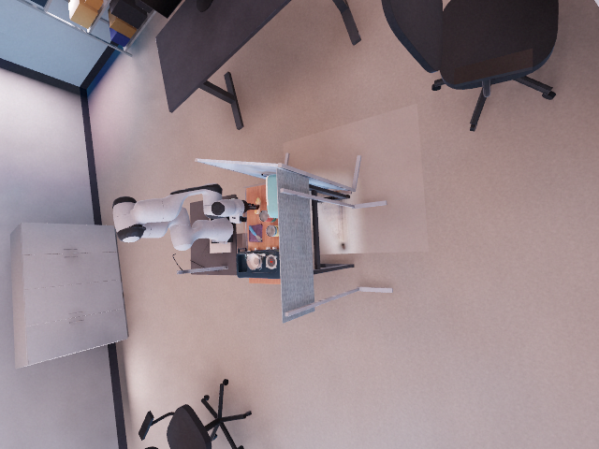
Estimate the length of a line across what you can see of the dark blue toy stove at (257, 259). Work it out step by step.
Physical size ≈ 17.9 cm
Edges: (257, 247), (258, 278)
Size in pixels = √((258 − 257)² + (278 − 247)²) = 31 px
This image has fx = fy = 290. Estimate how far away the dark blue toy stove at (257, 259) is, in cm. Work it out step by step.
Depth = focal length × physical size / size in pixels = 290 × 17.9 / 31 = 167.5 cm
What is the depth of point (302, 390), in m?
2.403
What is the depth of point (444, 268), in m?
1.857
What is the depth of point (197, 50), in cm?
218.5
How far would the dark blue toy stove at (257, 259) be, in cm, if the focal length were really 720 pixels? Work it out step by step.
Depth = focal length × physical size / size in pixels = 720 × 17.9 / 31 = 415.7 cm
